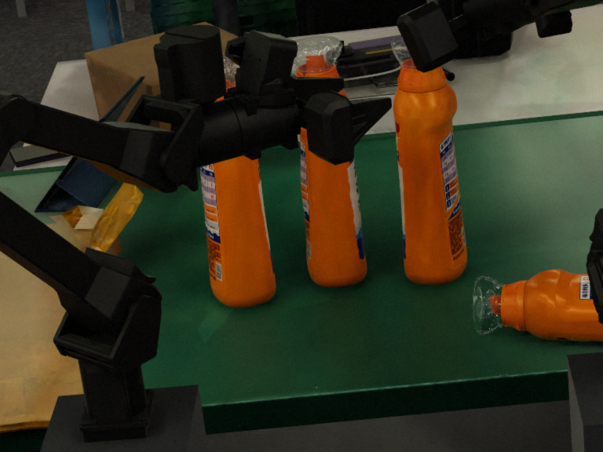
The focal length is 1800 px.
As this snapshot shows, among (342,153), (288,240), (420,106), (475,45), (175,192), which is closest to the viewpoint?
(342,153)

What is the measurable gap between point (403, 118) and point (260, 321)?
0.291 metres

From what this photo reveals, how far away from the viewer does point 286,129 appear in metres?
1.732

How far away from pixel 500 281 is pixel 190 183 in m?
0.570

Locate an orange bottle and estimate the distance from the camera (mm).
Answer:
[239, 284], 2135 mm

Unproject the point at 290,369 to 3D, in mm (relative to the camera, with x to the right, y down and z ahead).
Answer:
(-12, 159, 1998)

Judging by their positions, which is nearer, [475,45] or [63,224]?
[63,224]

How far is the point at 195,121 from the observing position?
1.657 meters

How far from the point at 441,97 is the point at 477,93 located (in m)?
0.768

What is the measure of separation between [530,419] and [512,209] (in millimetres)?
858

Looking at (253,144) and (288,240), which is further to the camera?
(288,240)

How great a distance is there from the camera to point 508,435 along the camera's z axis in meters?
3.134

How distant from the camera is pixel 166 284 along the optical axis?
224.8cm

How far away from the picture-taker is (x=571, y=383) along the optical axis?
1719mm

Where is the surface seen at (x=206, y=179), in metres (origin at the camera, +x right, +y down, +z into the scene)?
(-0.111, -0.055, 2.114)

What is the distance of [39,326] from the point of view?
7.117 feet

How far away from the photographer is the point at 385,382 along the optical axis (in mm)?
1945

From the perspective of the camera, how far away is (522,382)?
1.934 metres
